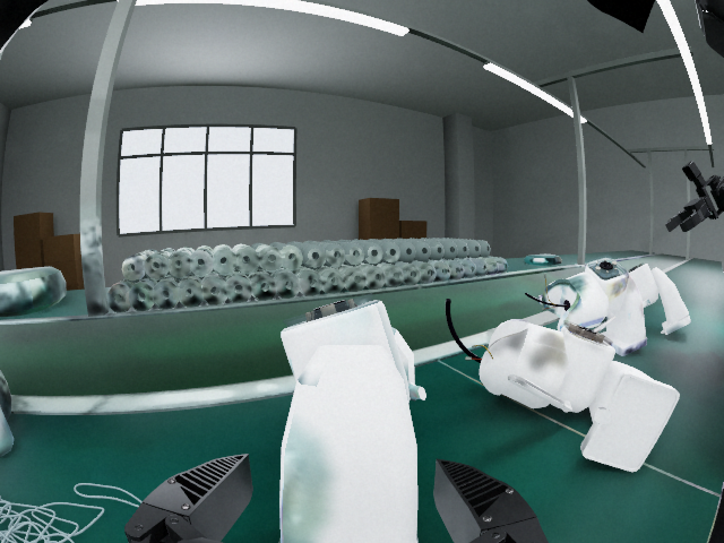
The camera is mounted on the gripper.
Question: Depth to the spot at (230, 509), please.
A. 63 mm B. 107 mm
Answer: B

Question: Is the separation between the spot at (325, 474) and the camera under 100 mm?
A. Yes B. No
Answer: B

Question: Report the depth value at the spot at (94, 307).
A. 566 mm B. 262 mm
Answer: A

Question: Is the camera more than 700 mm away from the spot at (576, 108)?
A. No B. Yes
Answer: B

